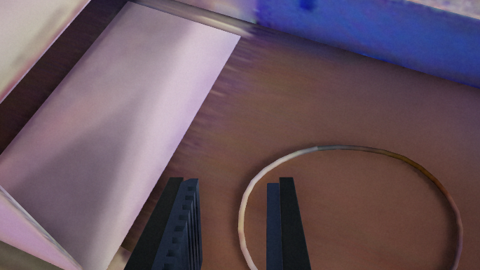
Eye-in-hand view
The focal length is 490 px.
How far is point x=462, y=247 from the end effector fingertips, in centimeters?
7.1
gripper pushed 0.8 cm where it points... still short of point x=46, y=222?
yep
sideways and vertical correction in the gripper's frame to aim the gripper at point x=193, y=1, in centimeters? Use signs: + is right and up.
(-2.1, 4.2)
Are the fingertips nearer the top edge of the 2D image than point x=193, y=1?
nope
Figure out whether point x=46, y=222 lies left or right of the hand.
left
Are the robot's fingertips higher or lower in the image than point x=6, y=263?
higher
